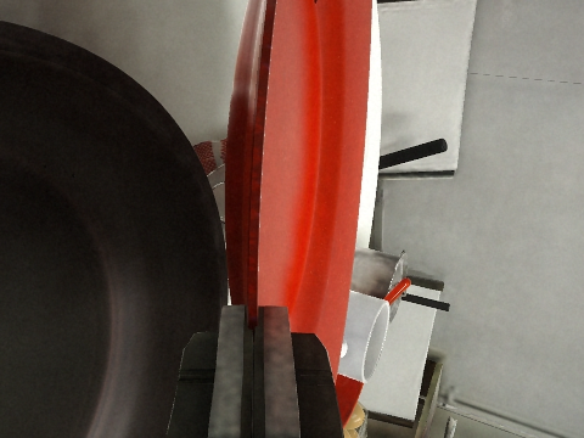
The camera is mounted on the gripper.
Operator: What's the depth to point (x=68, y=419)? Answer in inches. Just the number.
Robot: 11.3
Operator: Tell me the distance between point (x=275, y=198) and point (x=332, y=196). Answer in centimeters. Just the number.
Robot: 11.5
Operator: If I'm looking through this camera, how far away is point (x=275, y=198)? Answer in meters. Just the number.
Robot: 0.203
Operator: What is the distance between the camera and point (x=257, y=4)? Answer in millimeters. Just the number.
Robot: 138
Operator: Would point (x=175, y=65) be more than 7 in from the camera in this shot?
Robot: Yep
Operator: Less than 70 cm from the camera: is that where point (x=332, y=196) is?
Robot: Yep
